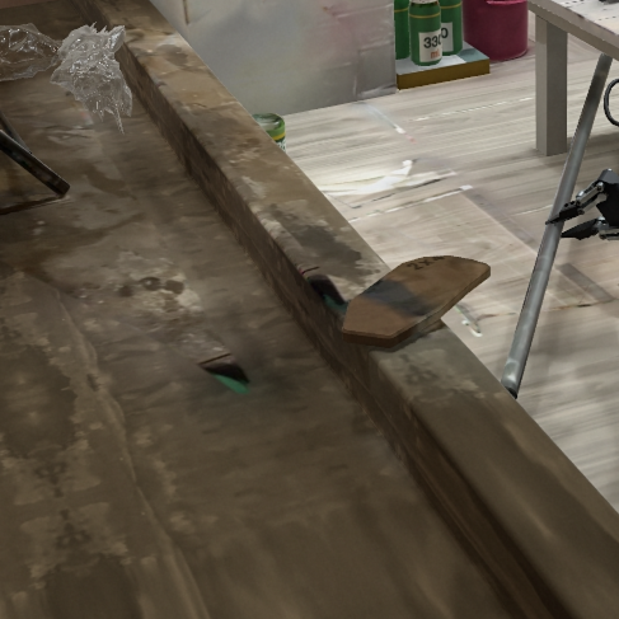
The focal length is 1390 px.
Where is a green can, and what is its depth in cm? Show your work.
Pixel: (431, 48)
Endpoints: (409, 31), (440, 29)
Apparent span = sqrt((440 - 409)^2 + (31 - 29)^2) = 31 px
Physical span ≈ 5.6 cm
Distance from the camera = focal length * physical span / apparent span = 1390 * 5.6 / 31 = 251.1 cm
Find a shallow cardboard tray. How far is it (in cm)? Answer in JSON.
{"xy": [479, 64], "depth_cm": 253.6}
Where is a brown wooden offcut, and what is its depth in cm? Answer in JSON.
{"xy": [401, 305], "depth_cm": 140.5}
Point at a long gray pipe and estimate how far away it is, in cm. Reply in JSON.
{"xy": [529, 309], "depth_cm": 161.6}
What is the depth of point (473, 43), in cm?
261.6
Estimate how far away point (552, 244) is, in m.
1.74
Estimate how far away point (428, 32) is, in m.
2.48
